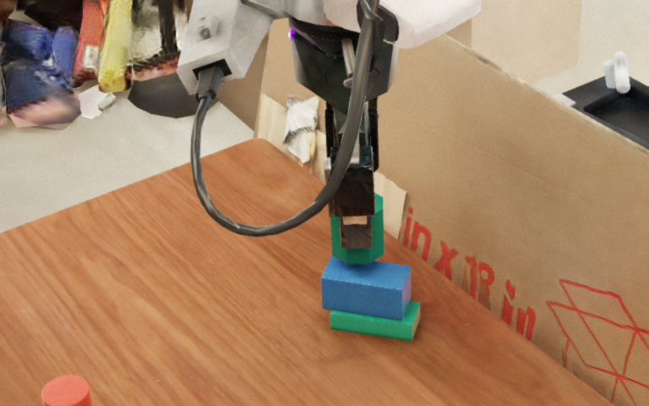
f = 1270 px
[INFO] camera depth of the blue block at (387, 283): 90 centimeters
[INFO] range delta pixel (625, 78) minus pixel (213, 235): 32 centimeters
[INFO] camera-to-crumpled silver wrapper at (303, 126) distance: 112 centimeters
